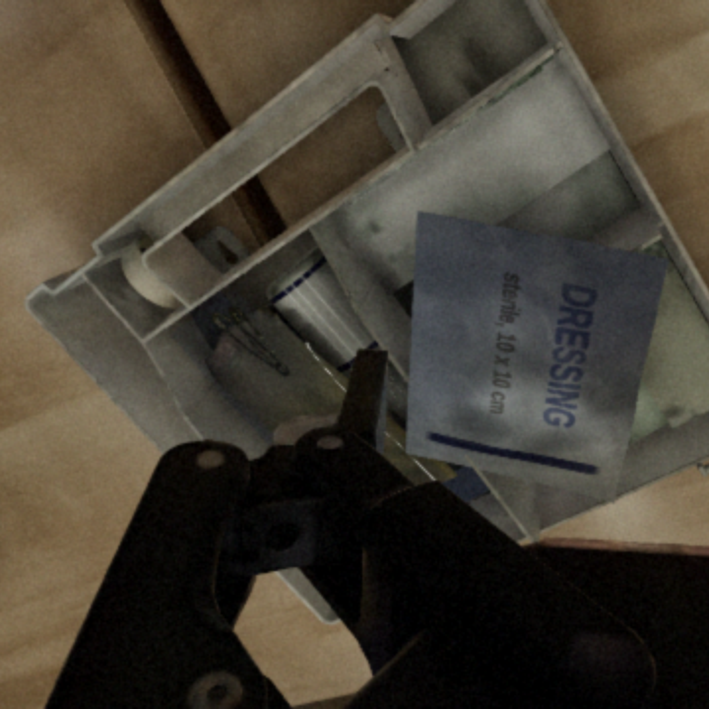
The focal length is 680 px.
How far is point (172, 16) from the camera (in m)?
0.258
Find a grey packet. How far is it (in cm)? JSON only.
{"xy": [515, 398], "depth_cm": 24.7}
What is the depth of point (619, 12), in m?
0.240
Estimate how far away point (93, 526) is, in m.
0.380
